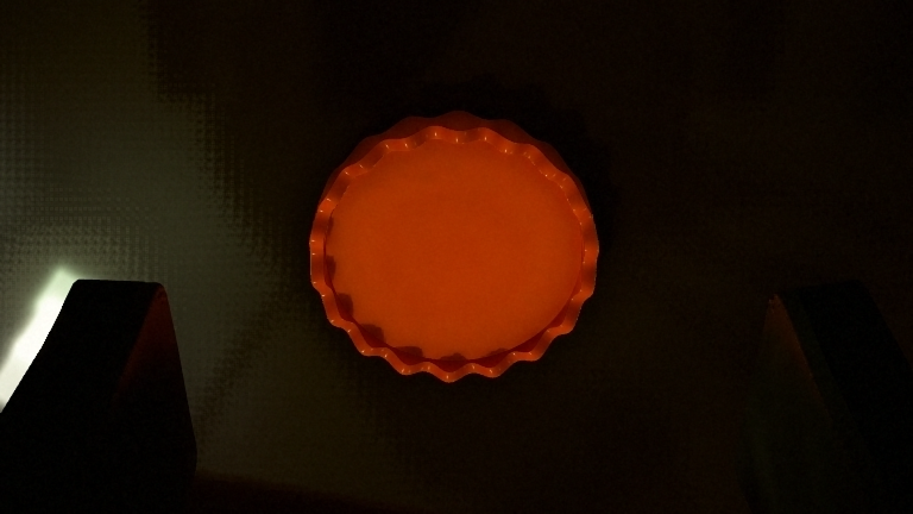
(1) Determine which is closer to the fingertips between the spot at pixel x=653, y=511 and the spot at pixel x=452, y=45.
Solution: spot at pixel x=452, y=45
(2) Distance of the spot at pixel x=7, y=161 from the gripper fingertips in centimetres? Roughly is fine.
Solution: 6
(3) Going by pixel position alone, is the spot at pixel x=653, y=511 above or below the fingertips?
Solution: below
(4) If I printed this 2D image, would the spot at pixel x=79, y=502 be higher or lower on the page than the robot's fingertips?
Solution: lower
